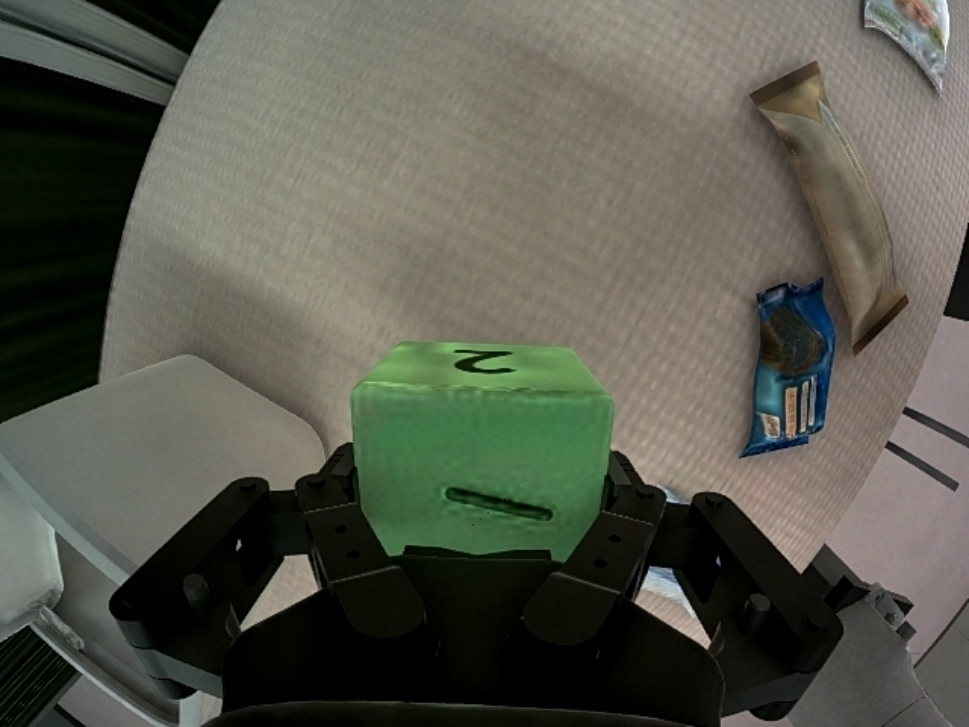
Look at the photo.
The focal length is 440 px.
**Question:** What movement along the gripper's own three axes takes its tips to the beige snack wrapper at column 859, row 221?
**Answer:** Right: 8.9in, up: 4.2in, forward: 2.6in.

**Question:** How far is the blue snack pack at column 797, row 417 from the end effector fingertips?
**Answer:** ~8.2in.

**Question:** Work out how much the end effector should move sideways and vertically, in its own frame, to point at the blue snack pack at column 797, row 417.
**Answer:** Right: 7.7in, down: 0.7in.

